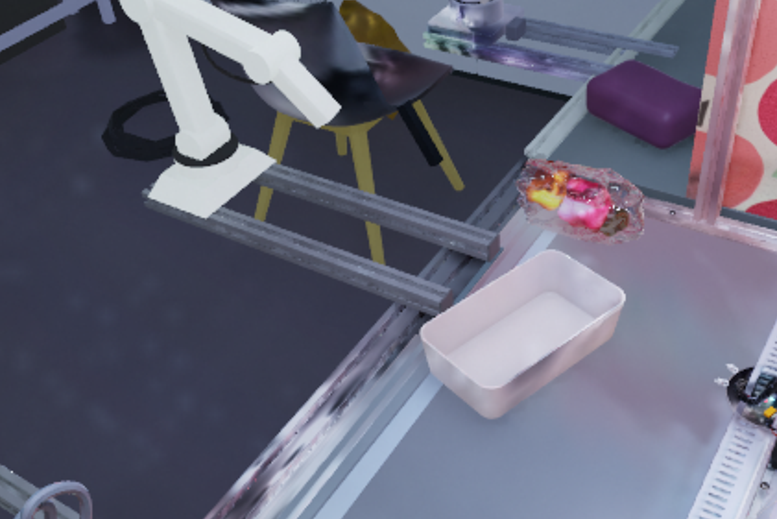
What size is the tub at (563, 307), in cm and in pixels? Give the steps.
Physical span ≈ 24.0 cm
Edges: (443, 383), (597, 274)
Apparent span = √((597 - 443)² + (383 - 274)²) = 189 px
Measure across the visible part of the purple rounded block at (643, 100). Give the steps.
Physical span ≈ 11.9 cm
Edges: (629, 134), (657, 70)
Apparent span = √((657 - 629)² + (134 - 70)²) = 70 px
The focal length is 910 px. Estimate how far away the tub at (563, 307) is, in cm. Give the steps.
Depth = focal length · physical span / apparent span = 910 · 24.0 / 189 = 115.6 cm
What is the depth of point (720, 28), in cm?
116.1
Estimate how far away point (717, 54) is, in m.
1.184
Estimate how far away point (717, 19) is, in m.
1.157
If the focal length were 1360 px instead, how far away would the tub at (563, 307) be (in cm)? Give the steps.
Depth = focal length · physical span / apparent span = 1360 · 24.0 / 189 = 172.7 cm
